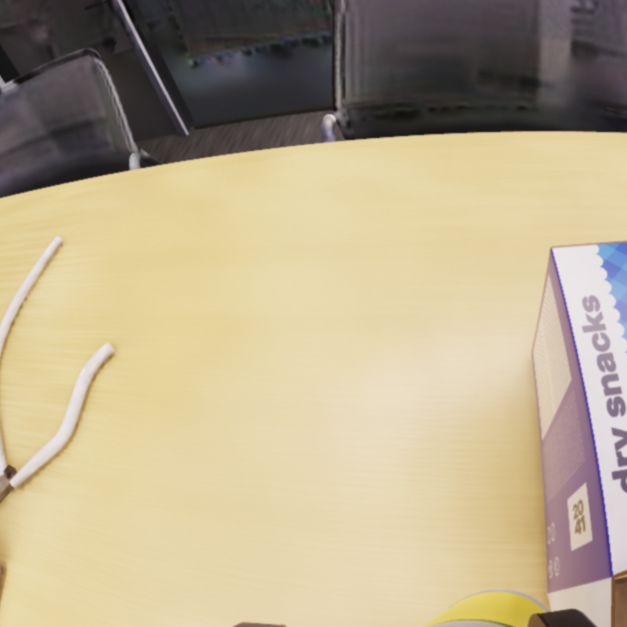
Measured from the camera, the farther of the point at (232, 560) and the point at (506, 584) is the point at (232, 560).
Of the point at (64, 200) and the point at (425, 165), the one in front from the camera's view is the point at (425, 165).
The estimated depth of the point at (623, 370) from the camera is 284 mm.
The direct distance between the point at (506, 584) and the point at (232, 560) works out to 250 mm.
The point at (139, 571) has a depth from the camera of 462 mm.
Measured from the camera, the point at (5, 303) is 759 mm away.
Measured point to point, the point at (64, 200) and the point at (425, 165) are 646 mm apart.
